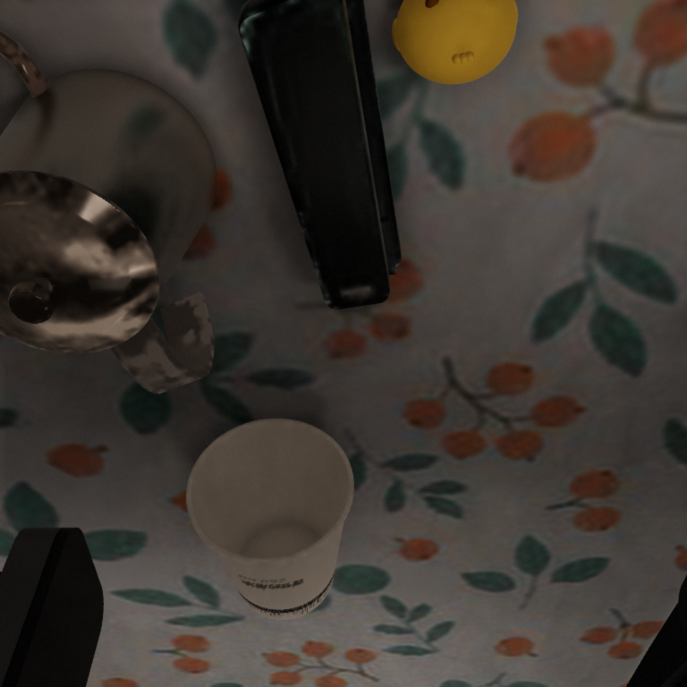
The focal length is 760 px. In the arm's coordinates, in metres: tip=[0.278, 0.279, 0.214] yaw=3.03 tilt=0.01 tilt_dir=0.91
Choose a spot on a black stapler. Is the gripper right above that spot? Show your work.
Black stapler: pixel (322, 75)
Going straight down, the gripper lands at: (368, 74)
Gap right in the picture ≈ -0.014 m
Gap up in the picture ≈ 0.010 m
Picture right, in the arm's axes = (cos(yaw), sin(yaw)) = (cos(3.03), sin(3.03)) = (-0.994, 0.111)
Picture up, in the arm's axes = (-sin(yaw), cos(yaw)) = (-0.111, -0.994)
Move = gap right × picture right + gap up × picture up = -0.014 × (-0.994, 0.111) + 0.010 × (-0.111, -0.994) = (0.013, -0.011) m
New position = tip + move = (0.278, 0.279) + (0.013, -0.011) = (0.291, 0.268) m
Distance to move = √(0.013² + (-0.011)²) = 0.017 m
Lined up (within 0.02 m)? 0.017 < 0.02, so yes
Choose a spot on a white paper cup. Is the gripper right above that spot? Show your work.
White paper cup: pixel (265, 518)
Going straight down, the gripper lands at: (368, 74)
Gap right in the picture ≈ -0.050 m
Gap up in the picture ≈ -0.245 m
Picture right, in the arm's axes = (cos(yaw), sin(yaw)) = (cos(3.03), sin(3.03)) = (-0.994, 0.111)
Picture up, in the arm's axes = (-sin(yaw), cos(yaw)) = (-0.111, -0.994)
Move = gap right × picture right + gap up × picture up = -0.050 × (-0.994, 0.111) + (-0.245) × (-0.111, -0.994) = (0.077, 0.238) m
New position = tip + move = (0.278, 0.279) + (0.077, 0.238) = (0.355, 0.517) m
Distance to move = √(0.077² + 0.238²) = 0.250 m
Lined up (within 0.02 m)? 0.250 ≥ 0.02, so no
